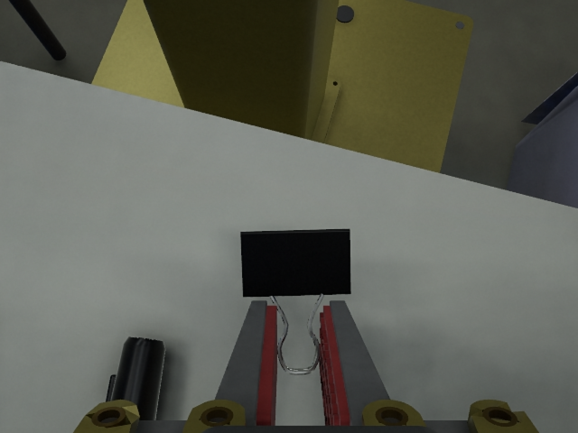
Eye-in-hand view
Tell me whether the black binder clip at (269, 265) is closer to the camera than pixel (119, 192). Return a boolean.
True
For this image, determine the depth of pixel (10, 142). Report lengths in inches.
9.8
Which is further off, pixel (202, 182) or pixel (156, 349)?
pixel (202, 182)
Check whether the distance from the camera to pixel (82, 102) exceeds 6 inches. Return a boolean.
True
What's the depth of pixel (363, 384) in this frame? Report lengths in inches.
4.6
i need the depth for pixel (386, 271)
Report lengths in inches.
9.2
